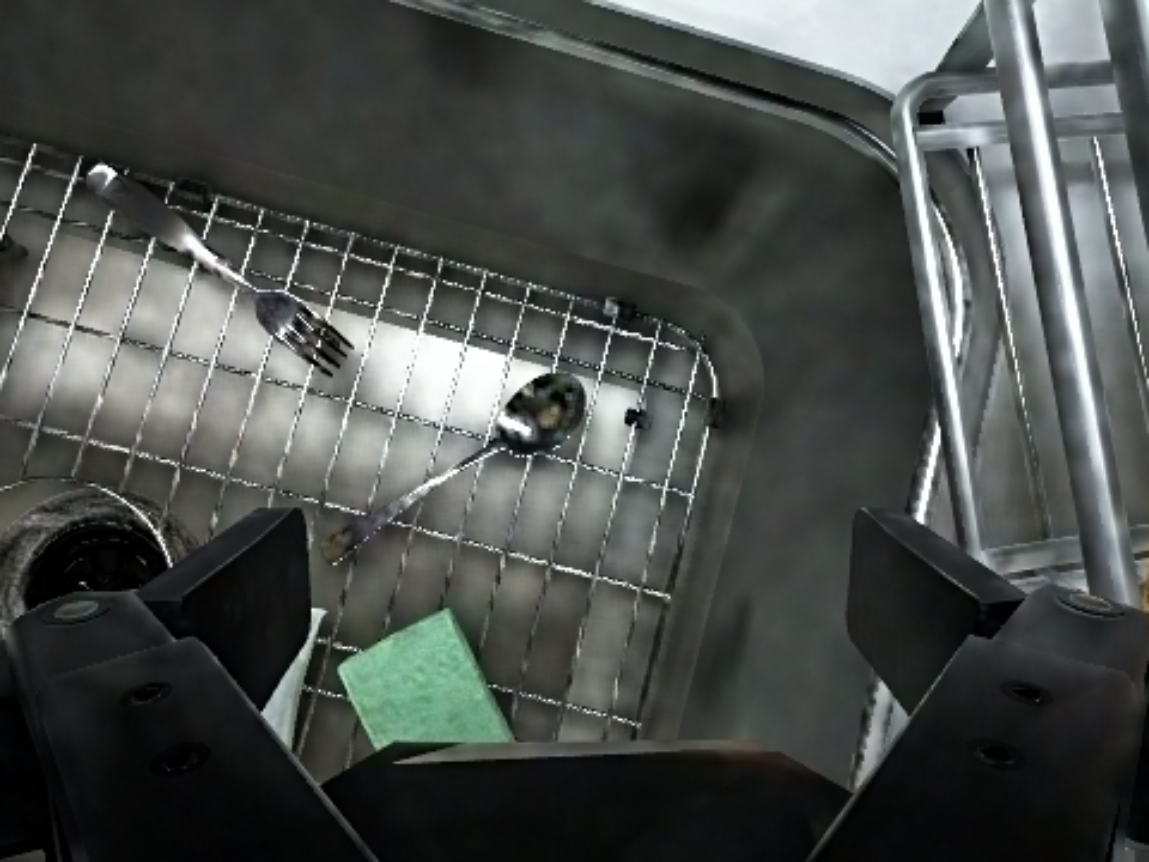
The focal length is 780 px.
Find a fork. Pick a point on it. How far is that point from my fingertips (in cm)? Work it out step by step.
Where the fingertips would meet: pixel (578, 537), depth ≈ 13.6 cm
Fork: pixel (120, 190), depth ≈ 44.9 cm
Ahead = object depth - fingertip depth = 44.9 - 13.6 = 31.3 cm
Right of the fingertips ≈ -26.0 cm
Down from the fingertips ≈ -15.7 cm
Total distance = sqrt(ahead^2 + right^2 + down^2) = sqrt(31.3^2 + (-26.0)^2 + (-15.7)^2) = 43.6 cm
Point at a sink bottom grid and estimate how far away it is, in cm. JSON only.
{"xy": [633, 420], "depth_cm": 45.7}
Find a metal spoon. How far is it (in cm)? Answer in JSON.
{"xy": [544, 422], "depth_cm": 45.1}
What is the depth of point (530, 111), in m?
0.319
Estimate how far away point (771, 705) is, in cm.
32.5
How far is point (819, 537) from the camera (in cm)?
32.5
